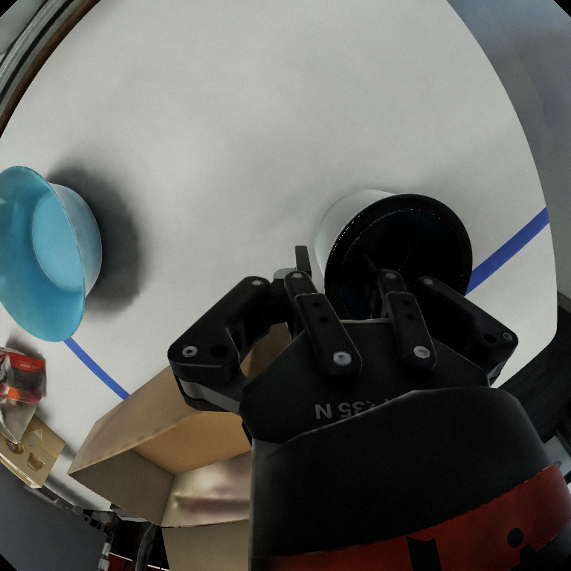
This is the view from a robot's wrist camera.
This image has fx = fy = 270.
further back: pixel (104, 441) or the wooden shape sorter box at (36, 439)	the wooden shape sorter box at (36, 439)
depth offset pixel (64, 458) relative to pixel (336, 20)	12.1in
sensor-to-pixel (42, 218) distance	8.4in
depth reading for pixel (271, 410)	2.6in
